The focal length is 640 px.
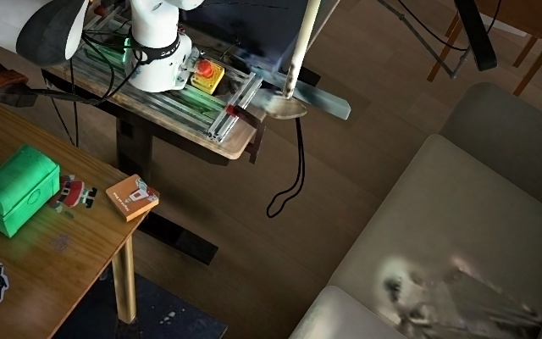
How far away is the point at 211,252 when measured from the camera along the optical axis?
214.8cm

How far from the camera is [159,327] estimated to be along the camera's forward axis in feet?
5.351

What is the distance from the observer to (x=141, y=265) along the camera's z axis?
2156 mm

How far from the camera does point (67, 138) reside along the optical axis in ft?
7.874

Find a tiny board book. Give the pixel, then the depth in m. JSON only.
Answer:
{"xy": [139, 194], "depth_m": 1.202}

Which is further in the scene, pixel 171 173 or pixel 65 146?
pixel 171 173

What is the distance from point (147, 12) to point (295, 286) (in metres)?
1.122

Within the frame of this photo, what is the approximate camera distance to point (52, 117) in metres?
2.444

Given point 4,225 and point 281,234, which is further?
point 281,234

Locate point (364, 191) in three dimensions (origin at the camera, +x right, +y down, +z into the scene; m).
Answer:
(0.366, 0.088, 2.521)

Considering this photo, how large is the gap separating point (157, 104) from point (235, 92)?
216 millimetres

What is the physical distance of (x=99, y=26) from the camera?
70.32 inches

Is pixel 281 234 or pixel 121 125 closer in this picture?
pixel 121 125

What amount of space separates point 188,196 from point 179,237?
0.797 feet

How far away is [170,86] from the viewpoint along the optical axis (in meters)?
1.670

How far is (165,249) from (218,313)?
0.962 ft

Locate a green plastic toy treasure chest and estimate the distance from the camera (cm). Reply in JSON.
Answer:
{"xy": [18, 188], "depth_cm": 107.2}

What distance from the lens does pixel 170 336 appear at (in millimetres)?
1624

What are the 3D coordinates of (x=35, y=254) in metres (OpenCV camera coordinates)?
(-0.407, 0.147, 1.110)
